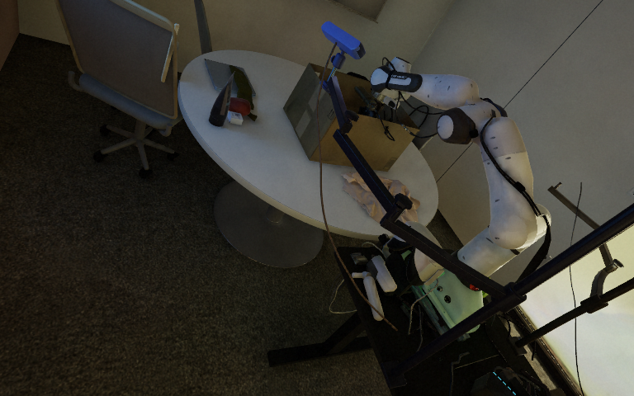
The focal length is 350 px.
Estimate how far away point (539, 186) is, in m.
2.52
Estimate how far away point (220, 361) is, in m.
1.44
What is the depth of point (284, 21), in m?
2.88
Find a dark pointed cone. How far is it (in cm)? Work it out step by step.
Position in the image: (222, 100)
Edges: (216, 119), (232, 74)
Span in pixels = √((232 - 216)² + (119 - 74)²) = 48 px
True span ≈ 17.9 cm
Depth = focal length · true span / span in pixels = 350 · 17.9 / 48 = 130.5 cm
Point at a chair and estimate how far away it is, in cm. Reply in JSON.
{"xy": [134, 80], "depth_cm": 151.1}
